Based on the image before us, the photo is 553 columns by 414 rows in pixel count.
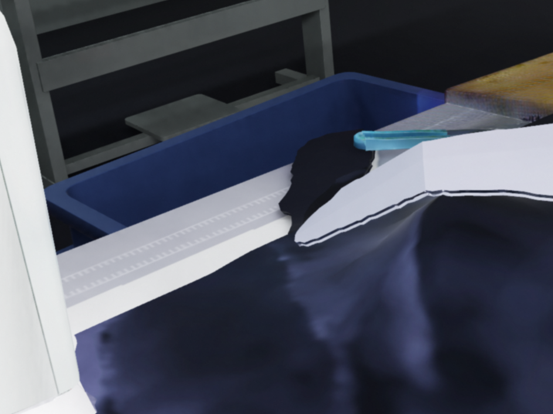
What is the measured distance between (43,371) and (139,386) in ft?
0.290

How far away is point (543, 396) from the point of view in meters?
0.362

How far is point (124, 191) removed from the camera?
1283 mm

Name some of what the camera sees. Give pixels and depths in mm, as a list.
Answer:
- light grey fabric strip [488, 158]: 465 mm

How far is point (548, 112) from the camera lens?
0.774 metres

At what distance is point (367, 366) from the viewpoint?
411 millimetres

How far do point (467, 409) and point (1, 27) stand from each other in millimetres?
225

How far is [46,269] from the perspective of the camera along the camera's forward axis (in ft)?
1.168

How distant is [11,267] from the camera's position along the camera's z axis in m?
0.347

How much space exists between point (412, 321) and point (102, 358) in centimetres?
16.2

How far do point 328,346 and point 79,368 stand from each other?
0.422ft

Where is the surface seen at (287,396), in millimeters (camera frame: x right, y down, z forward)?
(5, 83, 416)

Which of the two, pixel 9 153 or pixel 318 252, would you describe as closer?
pixel 9 153

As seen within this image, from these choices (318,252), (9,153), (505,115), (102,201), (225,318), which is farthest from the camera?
(102,201)

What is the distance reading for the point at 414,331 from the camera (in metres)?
0.411

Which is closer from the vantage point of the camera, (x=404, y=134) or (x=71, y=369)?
(x=71, y=369)

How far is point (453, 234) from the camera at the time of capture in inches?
16.68

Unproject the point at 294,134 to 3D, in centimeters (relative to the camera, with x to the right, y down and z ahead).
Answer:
(2.8, -11.1, 146.4)
